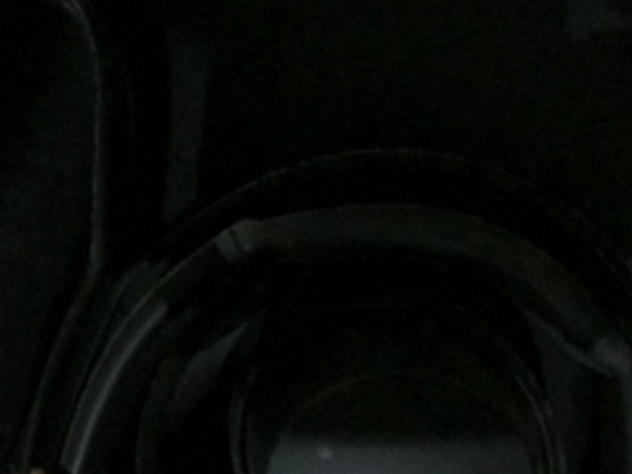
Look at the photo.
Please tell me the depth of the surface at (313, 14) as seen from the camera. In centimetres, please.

14.1 centimetres.

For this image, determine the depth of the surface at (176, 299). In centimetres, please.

That's 9.5 centimetres.

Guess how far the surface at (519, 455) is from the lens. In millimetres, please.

Depth: 74 millimetres.

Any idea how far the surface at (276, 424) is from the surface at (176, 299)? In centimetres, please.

Straight line: 3.4 centimetres.

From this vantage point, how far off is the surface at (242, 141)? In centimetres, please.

About 14.0 centimetres.

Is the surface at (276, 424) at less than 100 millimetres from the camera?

Yep.

